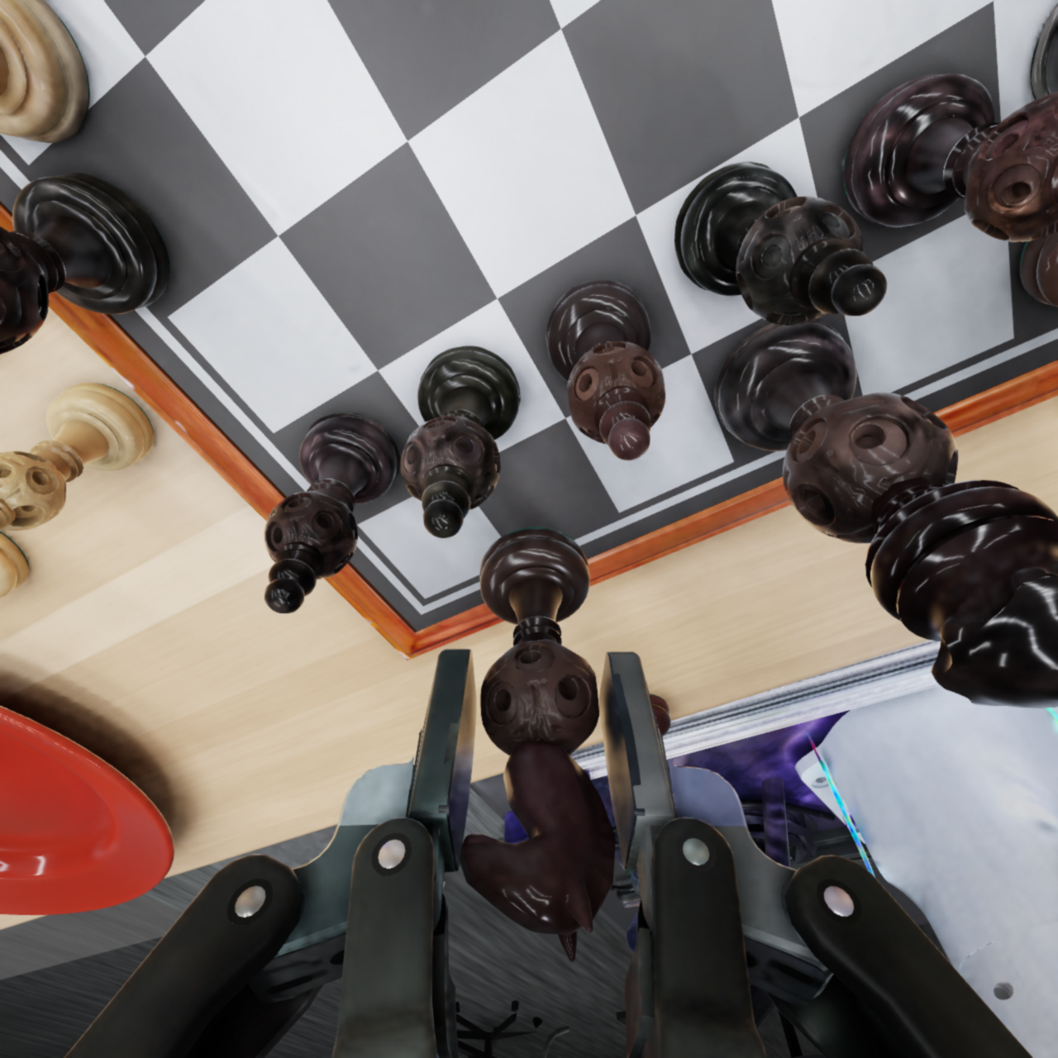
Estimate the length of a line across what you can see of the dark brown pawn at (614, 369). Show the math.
Real span ≈ 1.8 cm
Edge pixels: (567, 381), (655, 359)
Span in pixels = √((655 − 567)² + (381 − 359)²) = 91 px
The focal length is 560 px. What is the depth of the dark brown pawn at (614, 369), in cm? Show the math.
Distance from the camera = focal length × real span / span in pixels = 560 × 1.8 / 91 = 11.1 cm
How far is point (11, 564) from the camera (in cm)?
21.8
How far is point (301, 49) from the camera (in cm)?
11.9
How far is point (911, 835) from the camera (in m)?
0.35
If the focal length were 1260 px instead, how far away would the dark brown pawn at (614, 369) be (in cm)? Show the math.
Distance from the camera = focal length × real span / span in pixels = 1260 × 1.8 / 91 = 24.9 cm
